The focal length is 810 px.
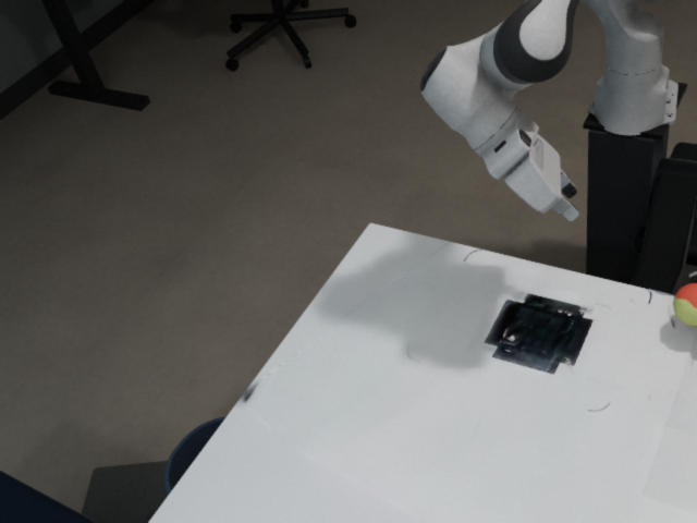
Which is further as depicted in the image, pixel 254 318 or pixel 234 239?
pixel 234 239

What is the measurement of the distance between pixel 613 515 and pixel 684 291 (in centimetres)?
35.9

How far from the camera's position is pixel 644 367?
1.236 meters

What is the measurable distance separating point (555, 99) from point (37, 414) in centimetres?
212.7

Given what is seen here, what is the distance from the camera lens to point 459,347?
133.3 cm

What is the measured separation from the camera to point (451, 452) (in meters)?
1.194

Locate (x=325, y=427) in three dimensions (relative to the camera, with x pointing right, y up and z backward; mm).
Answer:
(-37, -260, -1268)

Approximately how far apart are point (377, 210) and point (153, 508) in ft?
4.047

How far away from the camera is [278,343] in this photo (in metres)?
2.444

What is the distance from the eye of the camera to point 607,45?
1.658 m

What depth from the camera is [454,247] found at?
1.502 m

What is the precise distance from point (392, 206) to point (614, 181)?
106.6 centimetres

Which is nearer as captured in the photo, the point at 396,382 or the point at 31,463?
the point at 396,382

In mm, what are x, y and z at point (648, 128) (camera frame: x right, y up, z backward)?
(640, 285, -1725)

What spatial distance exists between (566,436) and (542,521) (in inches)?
5.51

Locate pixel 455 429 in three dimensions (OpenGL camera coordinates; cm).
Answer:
(16.2, -25.4, -122.0)

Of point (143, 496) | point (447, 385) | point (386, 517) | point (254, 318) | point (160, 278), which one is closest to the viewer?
point (386, 517)

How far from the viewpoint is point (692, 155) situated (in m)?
2.030

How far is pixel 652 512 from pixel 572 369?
25.4 centimetres

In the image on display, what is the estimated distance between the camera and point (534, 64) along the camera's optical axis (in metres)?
1.059

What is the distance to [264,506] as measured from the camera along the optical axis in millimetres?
1189

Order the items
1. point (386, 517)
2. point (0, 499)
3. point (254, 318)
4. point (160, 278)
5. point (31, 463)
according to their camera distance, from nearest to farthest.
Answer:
point (386, 517) < point (0, 499) < point (31, 463) < point (254, 318) < point (160, 278)
